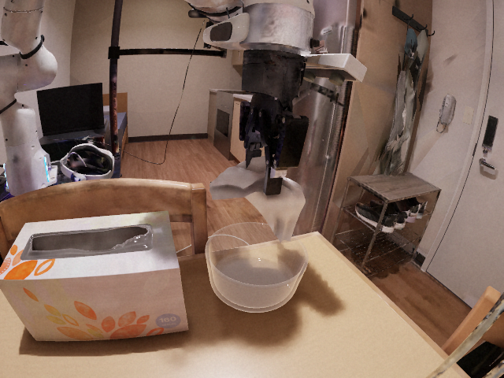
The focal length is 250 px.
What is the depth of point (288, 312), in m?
0.339
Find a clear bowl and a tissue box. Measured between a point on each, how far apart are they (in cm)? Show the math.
Clear bowl: pixel (250, 271), depth: about 40.7 cm
Tissue box: pixel (70, 261), depth: about 22.0 cm
Difference across the image: about 20.5 cm
Depth difference = 40.7 - 22.0 = 18.7 cm
Straight-line distance = sqrt(difference across the image^2 + depth difference^2) = sqrt(20.5^2 + 18.7^2) = 27.7 cm
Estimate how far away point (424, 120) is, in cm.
151.0
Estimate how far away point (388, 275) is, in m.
1.504
